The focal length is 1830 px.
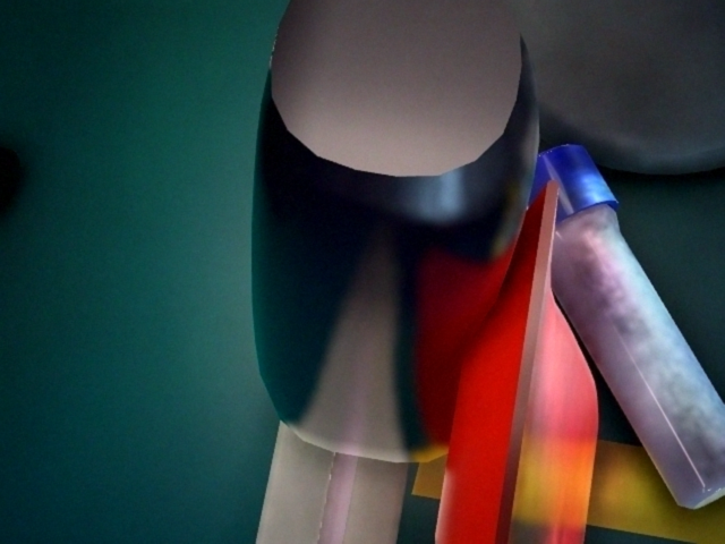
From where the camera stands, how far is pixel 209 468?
54.4 cm

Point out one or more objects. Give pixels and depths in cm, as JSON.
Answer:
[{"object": "small bottle", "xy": [691, 434], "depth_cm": 52.1}, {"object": "black curved cylinder", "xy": [411, 227], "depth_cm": 36.6}]

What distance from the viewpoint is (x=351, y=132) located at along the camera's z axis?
0.362 meters

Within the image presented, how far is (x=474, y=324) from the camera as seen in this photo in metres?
0.421

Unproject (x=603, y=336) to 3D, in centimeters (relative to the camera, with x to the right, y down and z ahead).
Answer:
(7.0, 1.9, 53.5)

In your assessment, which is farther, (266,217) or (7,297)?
(7,297)

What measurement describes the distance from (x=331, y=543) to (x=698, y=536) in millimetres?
108

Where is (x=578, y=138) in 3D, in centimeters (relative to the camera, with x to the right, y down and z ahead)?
(6.8, -4.2, 57.3)

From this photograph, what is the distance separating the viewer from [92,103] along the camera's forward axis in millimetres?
588

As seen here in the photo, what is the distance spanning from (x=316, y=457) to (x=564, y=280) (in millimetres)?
90

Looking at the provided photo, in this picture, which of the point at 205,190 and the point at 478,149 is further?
the point at 205,190

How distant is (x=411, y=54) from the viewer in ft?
1.211

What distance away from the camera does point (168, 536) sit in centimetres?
53.6

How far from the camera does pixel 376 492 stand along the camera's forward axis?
0.538 metres

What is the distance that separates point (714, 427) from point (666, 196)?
89 mm

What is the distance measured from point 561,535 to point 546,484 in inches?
1.21

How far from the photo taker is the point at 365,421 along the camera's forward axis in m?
0.477

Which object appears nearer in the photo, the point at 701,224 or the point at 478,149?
the point at 478,149
